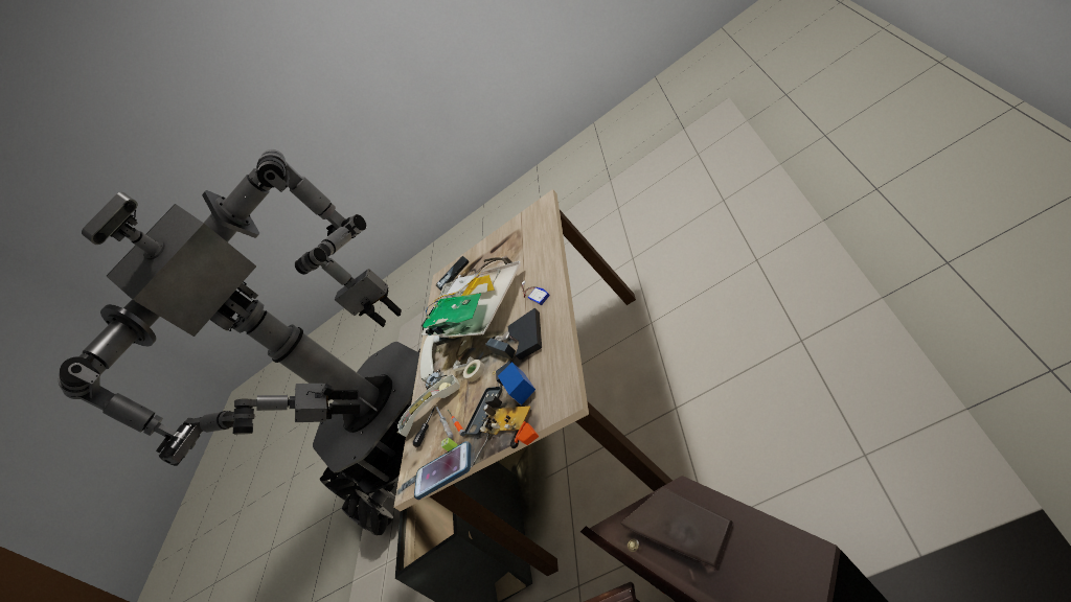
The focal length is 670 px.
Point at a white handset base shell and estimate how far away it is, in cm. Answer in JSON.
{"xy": [414, 408], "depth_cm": 180.7}
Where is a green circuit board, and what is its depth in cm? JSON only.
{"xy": [447, 316], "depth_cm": 186.8}
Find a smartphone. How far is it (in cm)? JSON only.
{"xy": [430, 483], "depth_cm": 159.0}
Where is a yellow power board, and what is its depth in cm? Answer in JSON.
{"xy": [503, 414], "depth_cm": 158.4}
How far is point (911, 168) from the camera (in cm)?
198.4
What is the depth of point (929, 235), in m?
1.792
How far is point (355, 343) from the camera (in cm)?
389.4
